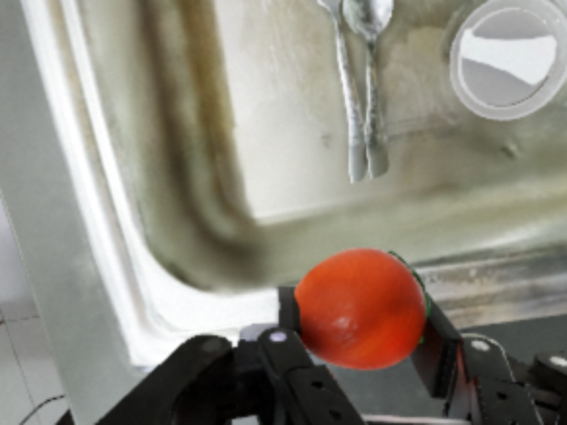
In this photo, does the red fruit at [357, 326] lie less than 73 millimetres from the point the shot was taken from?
No.
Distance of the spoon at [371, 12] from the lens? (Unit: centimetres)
35.3 centimetres.
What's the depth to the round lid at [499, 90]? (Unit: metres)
0.355 metres.
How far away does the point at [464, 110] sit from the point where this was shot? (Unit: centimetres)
35.8 centimetres.
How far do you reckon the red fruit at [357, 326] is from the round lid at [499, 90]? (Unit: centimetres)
29.7 centimetres.
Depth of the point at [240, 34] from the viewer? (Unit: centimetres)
35.7 centimetres.
